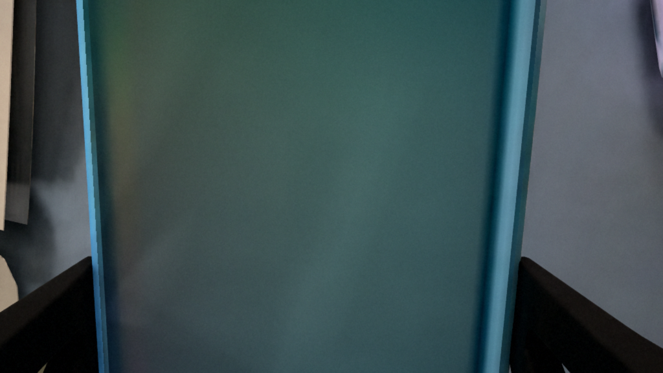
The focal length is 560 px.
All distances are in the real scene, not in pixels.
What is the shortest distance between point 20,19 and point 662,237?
20.3cm

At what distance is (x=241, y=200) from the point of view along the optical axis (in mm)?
105

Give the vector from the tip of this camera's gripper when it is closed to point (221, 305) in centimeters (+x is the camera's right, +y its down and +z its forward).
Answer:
(-1.7, 0.4, -0.8)

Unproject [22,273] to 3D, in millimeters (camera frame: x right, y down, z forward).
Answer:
(-103, 29, 186)

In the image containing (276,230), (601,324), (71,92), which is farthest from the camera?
(71,92)

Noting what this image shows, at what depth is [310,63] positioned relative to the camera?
0.329 feet

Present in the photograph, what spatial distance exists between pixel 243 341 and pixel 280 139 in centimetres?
4.1

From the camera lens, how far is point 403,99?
102 mm

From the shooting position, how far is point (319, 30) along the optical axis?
9.9 cm

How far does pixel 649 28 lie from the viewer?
0.560 feet

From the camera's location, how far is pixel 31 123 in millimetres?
155

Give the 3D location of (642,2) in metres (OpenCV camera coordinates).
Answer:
(0.094, -0.056, 0.169)

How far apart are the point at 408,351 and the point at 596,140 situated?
107 millimetres

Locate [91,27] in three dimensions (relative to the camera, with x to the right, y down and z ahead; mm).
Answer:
(-42, -28, 98)

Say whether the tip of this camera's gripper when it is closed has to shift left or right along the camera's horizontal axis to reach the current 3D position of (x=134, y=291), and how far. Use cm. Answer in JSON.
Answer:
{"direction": "left", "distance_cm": 3.3}

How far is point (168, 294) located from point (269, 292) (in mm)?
20

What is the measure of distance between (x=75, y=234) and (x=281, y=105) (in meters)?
0.12

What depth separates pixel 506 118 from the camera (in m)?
0.10

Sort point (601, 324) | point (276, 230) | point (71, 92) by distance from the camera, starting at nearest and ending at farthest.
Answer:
point (601, 324)
point (276, 230)
point (71, 92)

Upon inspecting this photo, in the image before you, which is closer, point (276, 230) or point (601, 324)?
point (601, 324)

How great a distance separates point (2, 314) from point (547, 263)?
0.16 meters

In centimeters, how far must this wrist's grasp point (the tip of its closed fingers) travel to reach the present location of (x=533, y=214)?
9.8

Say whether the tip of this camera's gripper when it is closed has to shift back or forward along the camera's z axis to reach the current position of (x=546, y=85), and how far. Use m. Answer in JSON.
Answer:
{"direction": "forward", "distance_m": 0.057}

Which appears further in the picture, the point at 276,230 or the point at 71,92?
the point at 71,92

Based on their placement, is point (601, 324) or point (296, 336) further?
point (296, 336)

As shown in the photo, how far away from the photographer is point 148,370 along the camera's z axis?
0.367ft

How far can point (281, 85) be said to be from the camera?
10.1 cm
